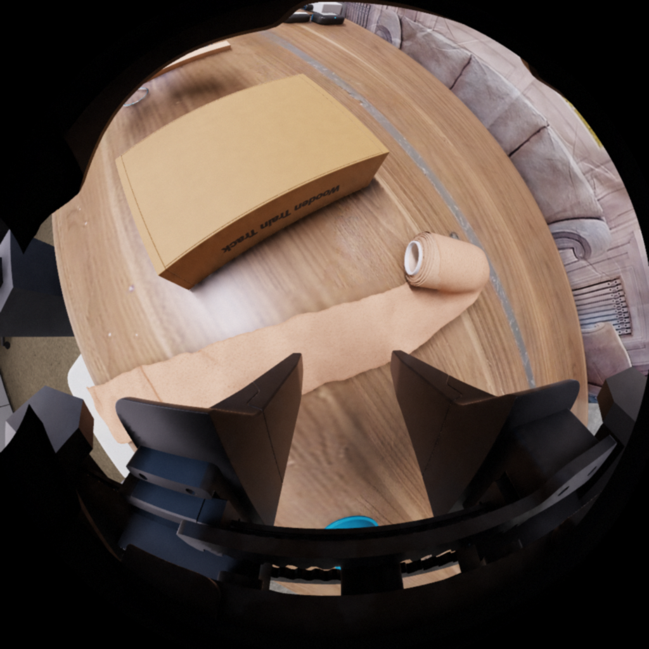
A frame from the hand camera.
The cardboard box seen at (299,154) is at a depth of 15.6 centimeters.
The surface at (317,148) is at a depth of 15.9 centimeters.
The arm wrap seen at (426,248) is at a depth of 18.8 centimeters.
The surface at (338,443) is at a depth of 21.6 centimeters.
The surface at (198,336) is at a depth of 19.8 centimeters.
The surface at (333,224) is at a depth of 22.3 centimeters.
